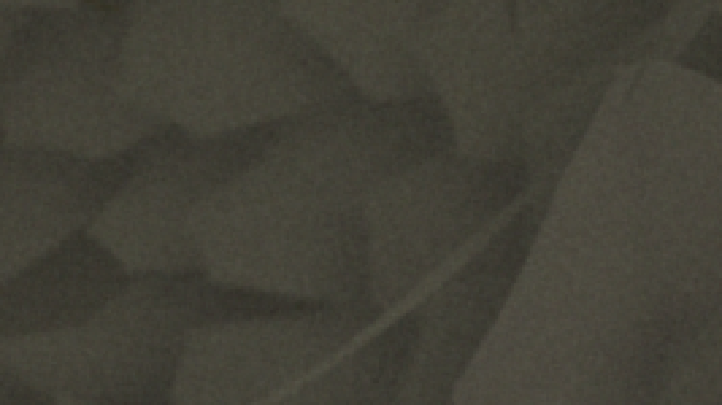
1. How far off is the spot at 166,193 from whoever took this picture?
4.3 centimetres
2. Compared with the spot at 663,41, is the spot at 31,171 farther from the camera?
yes
3. Using depth, how far is the spot at 166,193 from the spot at 31,171?
0.5 centimetres
